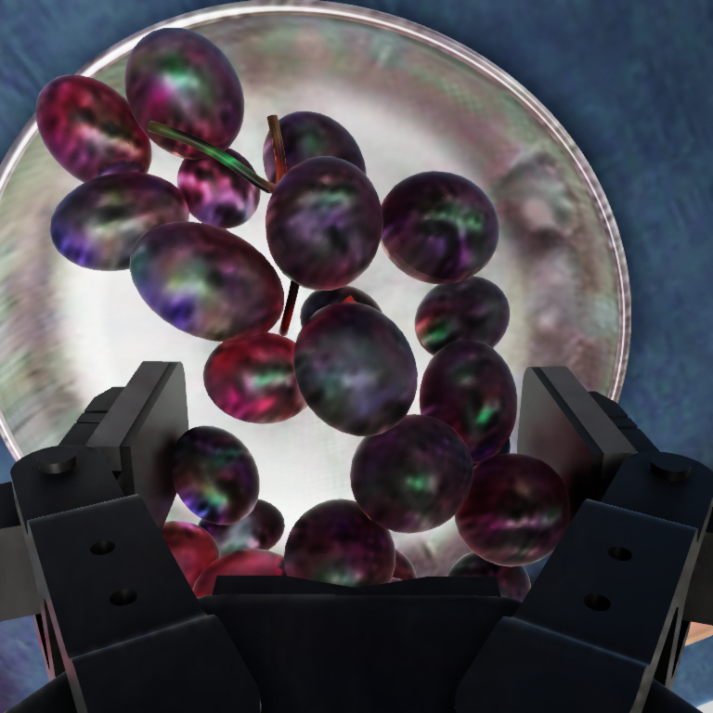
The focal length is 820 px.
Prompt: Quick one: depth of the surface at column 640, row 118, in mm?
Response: About 170 mm

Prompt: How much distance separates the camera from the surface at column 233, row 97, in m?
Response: About 0.124 m

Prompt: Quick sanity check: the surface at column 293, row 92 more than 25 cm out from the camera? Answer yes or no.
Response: No

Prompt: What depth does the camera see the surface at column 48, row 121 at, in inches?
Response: About 5.0 in

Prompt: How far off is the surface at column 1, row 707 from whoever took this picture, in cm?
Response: About 22.6 cm

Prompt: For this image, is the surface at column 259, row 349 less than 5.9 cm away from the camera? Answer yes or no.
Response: No

